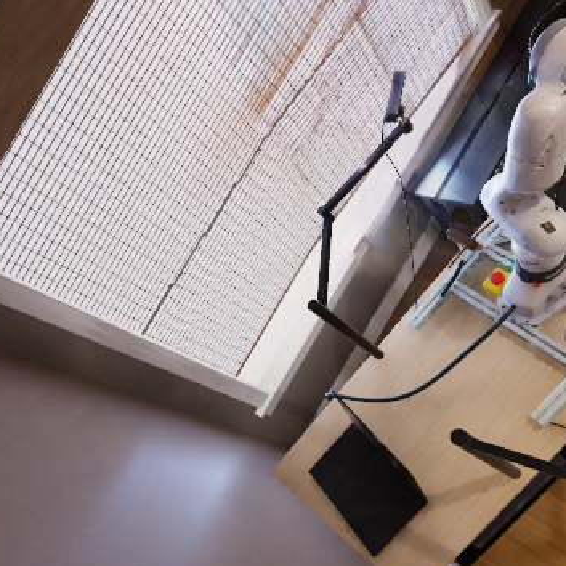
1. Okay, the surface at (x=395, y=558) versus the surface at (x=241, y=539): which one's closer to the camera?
surface at (x=241, y=539)
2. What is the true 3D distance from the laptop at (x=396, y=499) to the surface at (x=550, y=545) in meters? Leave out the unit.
0.81
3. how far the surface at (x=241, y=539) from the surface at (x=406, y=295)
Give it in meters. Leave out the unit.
1.78
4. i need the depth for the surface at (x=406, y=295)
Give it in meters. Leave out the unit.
2.56
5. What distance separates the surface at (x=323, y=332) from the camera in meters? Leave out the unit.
2.26
